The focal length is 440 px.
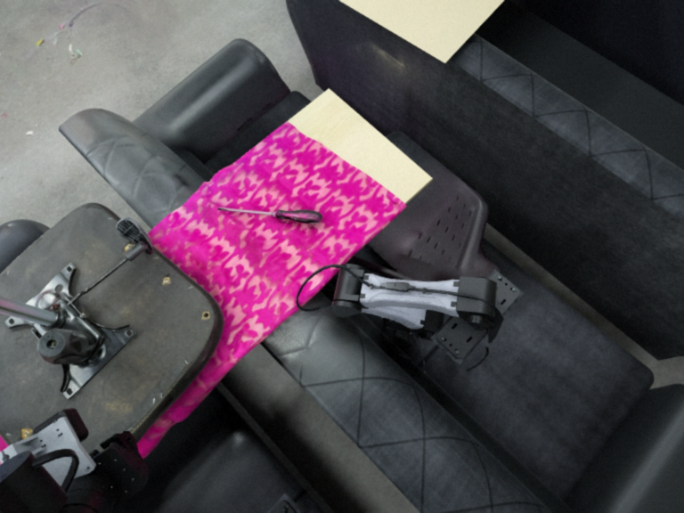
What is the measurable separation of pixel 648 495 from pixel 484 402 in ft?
1.36

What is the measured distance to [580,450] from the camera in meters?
1.14

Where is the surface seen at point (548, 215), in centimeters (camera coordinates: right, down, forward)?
(64.5, -12.7, 132.3)

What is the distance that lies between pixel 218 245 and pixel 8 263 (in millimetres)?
758

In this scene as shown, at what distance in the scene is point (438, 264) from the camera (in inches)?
52.80

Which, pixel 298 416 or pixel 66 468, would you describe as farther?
pixel 298 416

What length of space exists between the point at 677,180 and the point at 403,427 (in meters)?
0.85

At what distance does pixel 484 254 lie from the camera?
1.33 m

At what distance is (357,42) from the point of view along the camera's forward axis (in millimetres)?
1454

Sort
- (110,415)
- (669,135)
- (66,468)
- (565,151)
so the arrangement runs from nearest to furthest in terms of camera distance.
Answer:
(66,468) < (110,415) < (565,151) < (669,135)

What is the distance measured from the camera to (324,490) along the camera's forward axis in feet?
4.75

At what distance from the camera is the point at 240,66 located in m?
1.46

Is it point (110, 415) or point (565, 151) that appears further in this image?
point (565, 151)

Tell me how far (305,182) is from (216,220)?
226 mm

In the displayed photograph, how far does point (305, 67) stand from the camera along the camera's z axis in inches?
81.37

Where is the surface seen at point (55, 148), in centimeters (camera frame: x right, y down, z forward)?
(-128.3, -48.7, 204.9)

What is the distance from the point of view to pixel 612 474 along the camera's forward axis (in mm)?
988
